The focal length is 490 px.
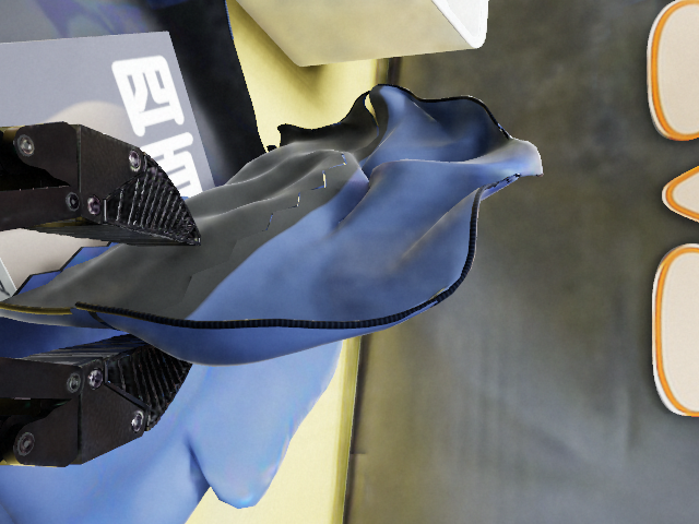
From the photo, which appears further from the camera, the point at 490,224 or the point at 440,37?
the point at 490,224

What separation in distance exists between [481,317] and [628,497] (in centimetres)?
21.6

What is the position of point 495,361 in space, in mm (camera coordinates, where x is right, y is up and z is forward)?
(157, -108, 521)

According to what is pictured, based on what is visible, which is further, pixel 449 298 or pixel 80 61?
pixel 449 298

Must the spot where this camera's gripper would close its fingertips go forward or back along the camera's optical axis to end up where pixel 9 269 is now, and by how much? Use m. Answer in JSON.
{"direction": "forward", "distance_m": 0.047}

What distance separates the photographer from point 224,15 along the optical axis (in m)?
0.34

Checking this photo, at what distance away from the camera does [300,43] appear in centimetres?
48.1

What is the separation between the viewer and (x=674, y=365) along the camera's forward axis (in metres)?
0.43

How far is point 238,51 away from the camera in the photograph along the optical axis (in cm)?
44.0

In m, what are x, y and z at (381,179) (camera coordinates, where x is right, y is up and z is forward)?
(0.015, 0.038, 0.225)

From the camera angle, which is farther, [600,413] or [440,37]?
[600,413]

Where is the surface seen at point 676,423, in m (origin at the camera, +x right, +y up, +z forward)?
(0.302, -0.149, 0.441)

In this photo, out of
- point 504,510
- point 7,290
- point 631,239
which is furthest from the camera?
point 504,510

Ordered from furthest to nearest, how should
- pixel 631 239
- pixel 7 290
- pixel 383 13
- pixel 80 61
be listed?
pixel 631 239, pixel 383 13, pixel 80 61, pixel 7 290

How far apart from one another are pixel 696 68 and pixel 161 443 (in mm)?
503

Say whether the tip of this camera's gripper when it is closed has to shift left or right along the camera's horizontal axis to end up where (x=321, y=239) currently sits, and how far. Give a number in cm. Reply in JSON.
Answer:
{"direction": "right", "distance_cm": 5.8}

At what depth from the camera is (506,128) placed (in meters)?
0.53

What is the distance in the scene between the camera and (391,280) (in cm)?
15.3

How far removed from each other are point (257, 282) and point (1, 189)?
0.08 meters

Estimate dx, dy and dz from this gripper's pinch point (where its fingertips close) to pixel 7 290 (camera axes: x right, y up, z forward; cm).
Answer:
(-10.1, -0.4, 5.4)

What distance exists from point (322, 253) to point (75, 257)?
0.435 ft

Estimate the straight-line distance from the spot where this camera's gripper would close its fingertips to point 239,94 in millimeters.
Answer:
225

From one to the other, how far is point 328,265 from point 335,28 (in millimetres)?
343

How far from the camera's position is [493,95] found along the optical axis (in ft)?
1.80

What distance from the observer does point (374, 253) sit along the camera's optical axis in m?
0.18

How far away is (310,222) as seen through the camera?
220mm

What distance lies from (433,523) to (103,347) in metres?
0.49
